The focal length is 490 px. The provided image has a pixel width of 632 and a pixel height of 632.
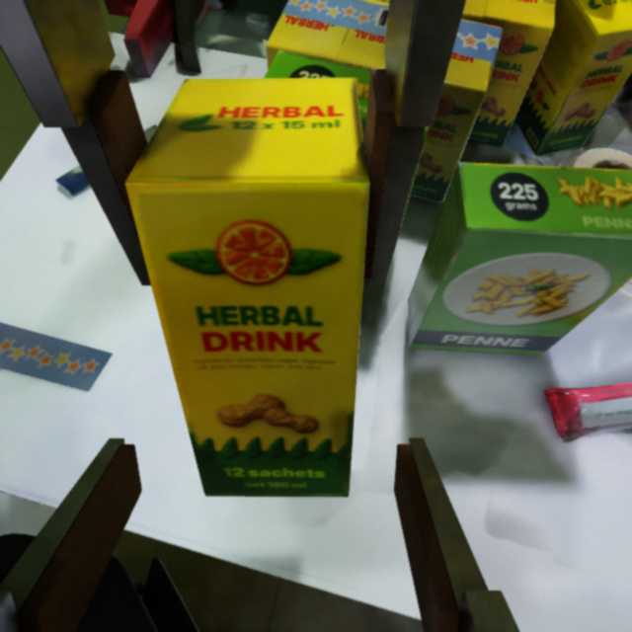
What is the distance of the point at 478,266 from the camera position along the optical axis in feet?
0.813

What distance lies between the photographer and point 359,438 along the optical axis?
1.062ft

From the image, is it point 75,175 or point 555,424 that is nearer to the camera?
point 555,424

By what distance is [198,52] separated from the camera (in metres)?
0.483

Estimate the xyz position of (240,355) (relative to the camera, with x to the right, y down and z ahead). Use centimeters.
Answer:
(-1.9, 1.0, 12.5)

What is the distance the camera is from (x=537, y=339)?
32.3 centimetres

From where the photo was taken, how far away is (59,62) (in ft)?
0.252

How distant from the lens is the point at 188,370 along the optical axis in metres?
0.127

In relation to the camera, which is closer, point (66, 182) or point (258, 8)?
point (66, 182)

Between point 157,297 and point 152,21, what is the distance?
1.485 feet

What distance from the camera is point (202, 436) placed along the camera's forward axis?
0.146 m

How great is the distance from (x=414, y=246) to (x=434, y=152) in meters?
0.072

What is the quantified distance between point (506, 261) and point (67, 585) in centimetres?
22.1

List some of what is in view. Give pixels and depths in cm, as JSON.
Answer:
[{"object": "blue printed strip", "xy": [52, 365], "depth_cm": 34.4}, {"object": "yellow box", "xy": [216, 197], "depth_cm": 9.5}, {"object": "pink snack bar", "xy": [576, 419], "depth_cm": 32.2}]

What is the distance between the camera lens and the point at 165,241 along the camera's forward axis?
102 millimetres

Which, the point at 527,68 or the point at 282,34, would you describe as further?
the point at 527,68

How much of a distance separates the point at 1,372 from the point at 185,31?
1.126 ft

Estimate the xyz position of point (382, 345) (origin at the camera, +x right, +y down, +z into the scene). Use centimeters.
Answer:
(4.8, 2.1, 35.3)
